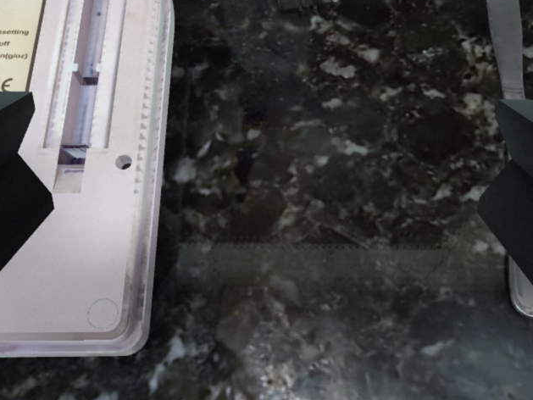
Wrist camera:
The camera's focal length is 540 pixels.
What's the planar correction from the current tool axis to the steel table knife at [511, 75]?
Go 4.8in right and 1.0in down.

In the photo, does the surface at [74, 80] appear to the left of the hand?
yes

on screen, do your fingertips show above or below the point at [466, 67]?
The fingertips appear below the point at [466, 67] in the shot.

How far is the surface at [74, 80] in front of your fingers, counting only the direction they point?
5.4in in the pointing direction.

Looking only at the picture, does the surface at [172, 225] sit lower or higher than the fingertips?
The surface at [172, 225] is lower in the picture.

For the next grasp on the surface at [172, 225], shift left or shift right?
Left for the surface at [172, 225].

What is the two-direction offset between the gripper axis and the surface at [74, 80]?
Move 3.5in left and 0.8in down.

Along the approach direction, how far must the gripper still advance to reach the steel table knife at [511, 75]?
6.8in in the pointing direction.

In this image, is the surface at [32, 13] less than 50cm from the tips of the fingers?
yes

